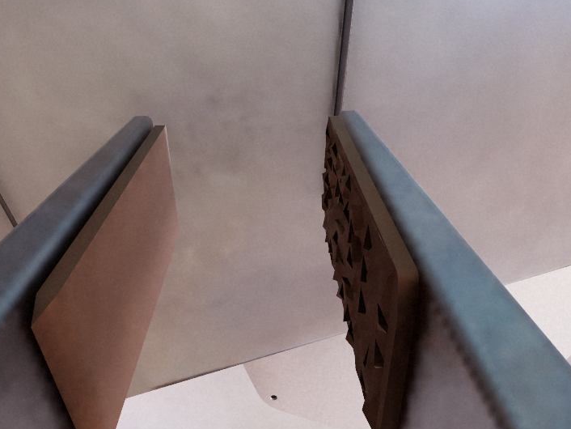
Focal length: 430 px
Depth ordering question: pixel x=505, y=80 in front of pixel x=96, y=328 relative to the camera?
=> no
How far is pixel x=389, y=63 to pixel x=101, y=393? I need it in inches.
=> 5.1 in
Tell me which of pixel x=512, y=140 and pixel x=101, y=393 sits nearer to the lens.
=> pixel x=101, y=393
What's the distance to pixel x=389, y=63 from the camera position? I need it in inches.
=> 5.5 in
